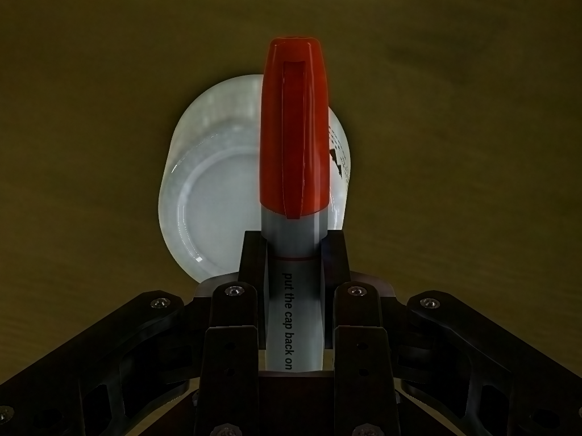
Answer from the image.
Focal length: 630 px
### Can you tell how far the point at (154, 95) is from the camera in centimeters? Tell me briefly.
The distance between the lens and the point at (154, 95) is 32.0 centimeters.

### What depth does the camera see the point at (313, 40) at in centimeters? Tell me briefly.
The depth of the point at (313, 40) is 17.9 centimeters.

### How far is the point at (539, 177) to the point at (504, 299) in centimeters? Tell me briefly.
Taking depth into account, the point at (539, 177) and the point at (504, 299) are 7.3 centimeters apart.

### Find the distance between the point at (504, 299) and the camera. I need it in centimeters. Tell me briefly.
The estimated depth of the point at (504, 299) from the camera is 35.7 centimeters.

